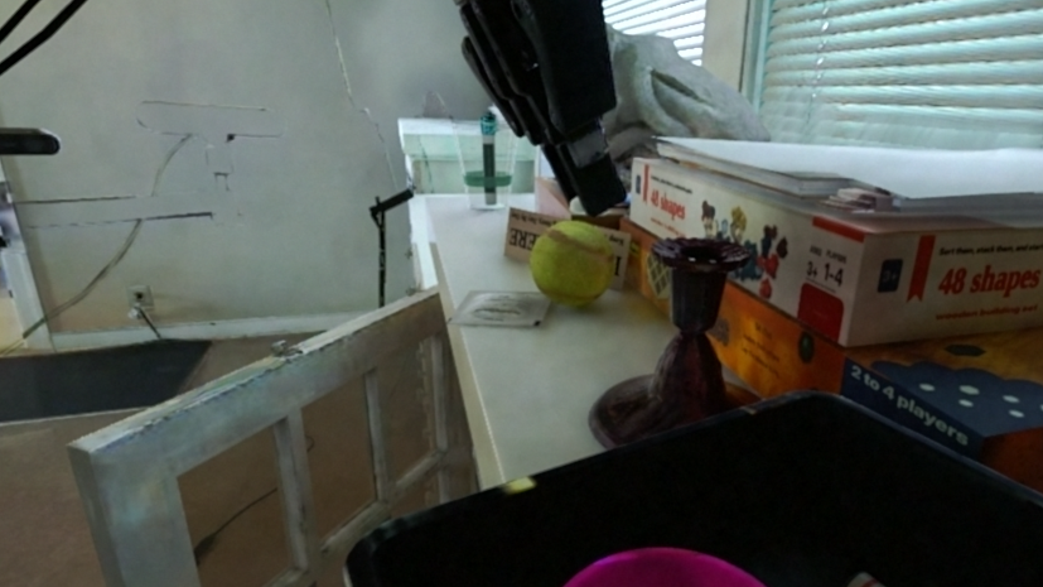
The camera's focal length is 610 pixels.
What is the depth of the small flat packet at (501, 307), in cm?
44.7
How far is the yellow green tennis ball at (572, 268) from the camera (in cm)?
44.5
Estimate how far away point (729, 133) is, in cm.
59.6
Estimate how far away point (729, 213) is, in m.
0.348
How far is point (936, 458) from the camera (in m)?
0.189
